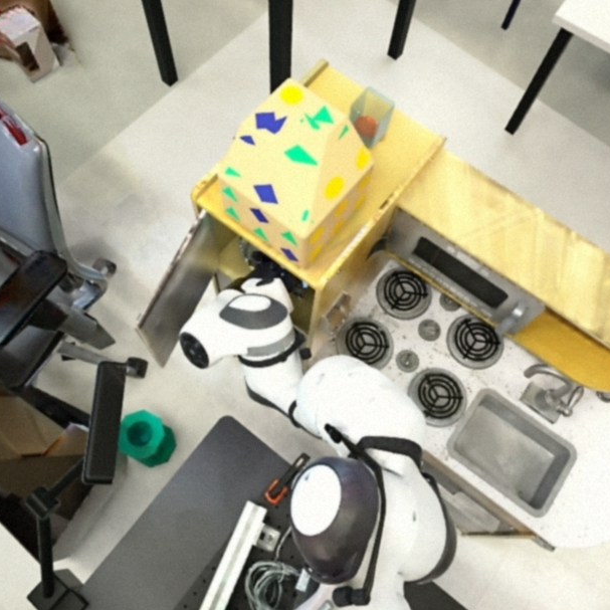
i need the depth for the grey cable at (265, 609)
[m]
About 1.08 meters.
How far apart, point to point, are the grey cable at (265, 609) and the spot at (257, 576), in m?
About 0.06 meters.
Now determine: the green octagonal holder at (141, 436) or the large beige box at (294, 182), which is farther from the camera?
The green octagonal holder.
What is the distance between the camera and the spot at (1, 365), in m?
About 1.43 meters.
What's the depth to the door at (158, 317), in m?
About 1.05 meters.
